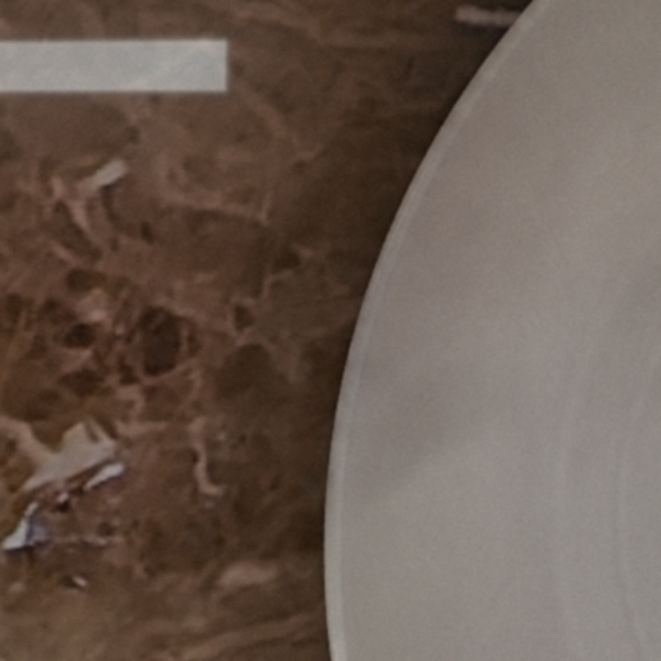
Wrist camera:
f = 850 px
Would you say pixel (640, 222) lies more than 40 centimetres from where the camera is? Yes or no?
no
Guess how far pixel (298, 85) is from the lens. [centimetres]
16.7
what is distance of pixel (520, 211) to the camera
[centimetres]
14.1
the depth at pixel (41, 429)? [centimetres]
17.3
